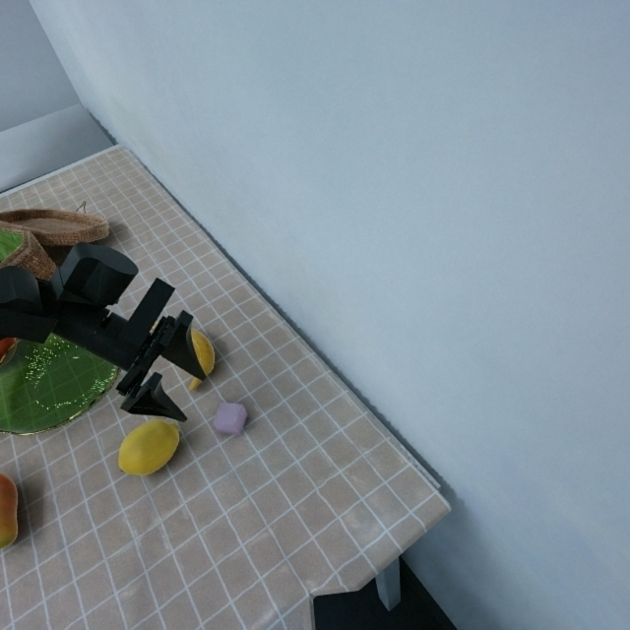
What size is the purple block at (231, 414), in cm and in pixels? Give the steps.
Actual span ≈ 4.5 cm
Opposite edges: (225, 432), (235, 403)
Apparent span = √((235 - 225)² + (432 - 403)²) = 31 px
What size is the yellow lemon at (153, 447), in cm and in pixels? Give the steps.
Actual span ≈ 7.4 cm
Opposite edges: (120, 447), (176, 447)
Apparent span = 176 - 120 = 56 px
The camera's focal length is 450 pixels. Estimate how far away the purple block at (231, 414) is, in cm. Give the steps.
Depth = focal length · actual span / apparent span = 450 · 4.5 / 31 = 65.3 cm
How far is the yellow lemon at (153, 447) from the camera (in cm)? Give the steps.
Depth = focal length · actual span / apparent span = 450 · 7.4 / 56 = 59.5 cm
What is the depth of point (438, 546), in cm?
79.9
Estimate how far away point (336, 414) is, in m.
0.67
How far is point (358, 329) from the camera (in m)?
0.58
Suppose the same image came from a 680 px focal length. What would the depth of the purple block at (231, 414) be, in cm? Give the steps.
Depth = focal length · actual span / apparent span = 680 · 4.5 / 31 = 98.7 cm
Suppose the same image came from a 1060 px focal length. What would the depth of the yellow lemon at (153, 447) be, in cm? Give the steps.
Depth = focal length · actual span / apparent span = 1060 · 7.4 / 56 = 140.1 cm
